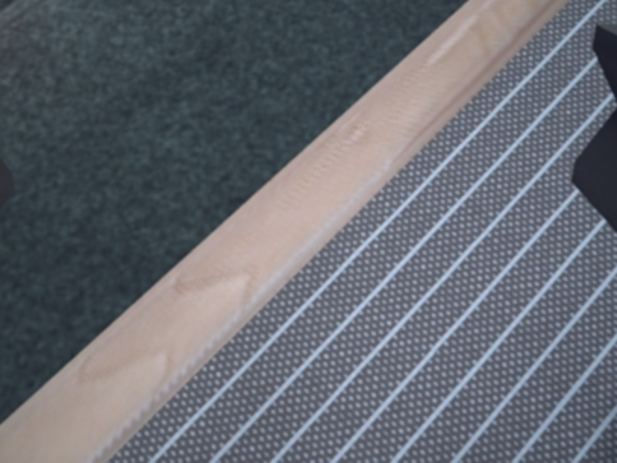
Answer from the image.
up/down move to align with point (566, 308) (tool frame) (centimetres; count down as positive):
10
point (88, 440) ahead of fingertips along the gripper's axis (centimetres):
7
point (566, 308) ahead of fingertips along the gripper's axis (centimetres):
9
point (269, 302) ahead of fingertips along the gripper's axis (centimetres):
9
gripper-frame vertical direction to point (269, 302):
down
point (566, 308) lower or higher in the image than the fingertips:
lower
